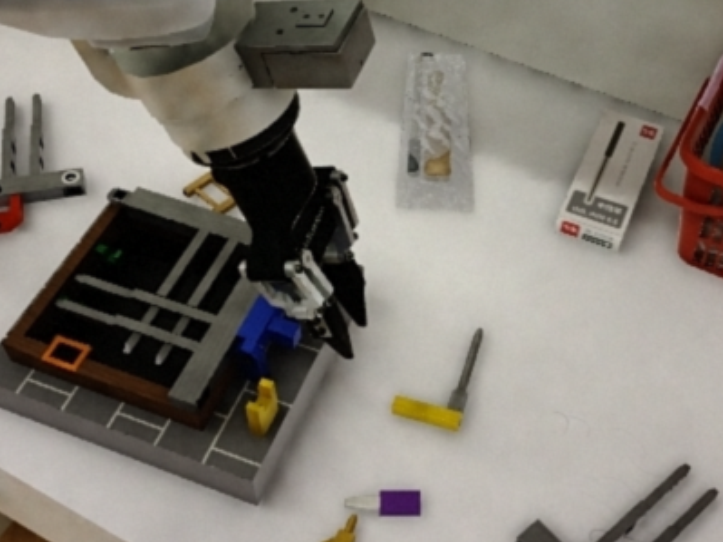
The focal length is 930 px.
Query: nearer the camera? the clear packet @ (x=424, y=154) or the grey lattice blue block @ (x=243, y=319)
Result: The grey lattice blue block
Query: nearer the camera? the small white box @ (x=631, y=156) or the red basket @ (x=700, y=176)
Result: The red basket
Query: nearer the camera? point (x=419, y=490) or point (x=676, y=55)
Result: Point (x=419, y=490)
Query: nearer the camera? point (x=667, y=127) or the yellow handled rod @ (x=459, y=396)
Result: The yellow handled rod @ (x=459, y=396)
